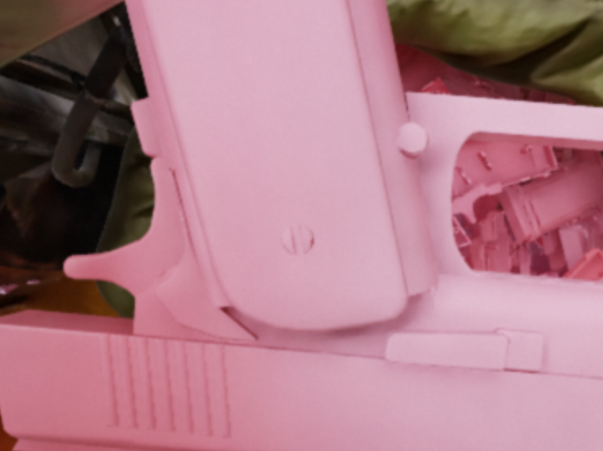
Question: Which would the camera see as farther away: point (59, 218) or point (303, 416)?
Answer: Between point (59, 218) and point (303, 416), the object deeper in the scene is point (59, 218).

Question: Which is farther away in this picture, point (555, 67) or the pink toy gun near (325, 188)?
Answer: Depth comparison of point (555, 67) and the pink toy gun near (325, 188): the farther is point (555, 67).

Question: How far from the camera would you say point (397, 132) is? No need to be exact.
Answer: The picture puts point (397, 132) at a depth of 8cm.

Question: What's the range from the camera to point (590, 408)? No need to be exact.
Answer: Point (590, 408) has a depth from the camera of 8cm.

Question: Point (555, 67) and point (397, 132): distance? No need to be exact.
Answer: The 3D distance between point (555, 67) and point (397, 132) comes to 26cm.

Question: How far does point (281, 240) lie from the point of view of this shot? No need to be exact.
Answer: Along the camera's viewing axis, point (281, 240) is 7cm out.

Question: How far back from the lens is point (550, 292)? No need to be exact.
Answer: Point (550, 292) is at a depth of 8cm.

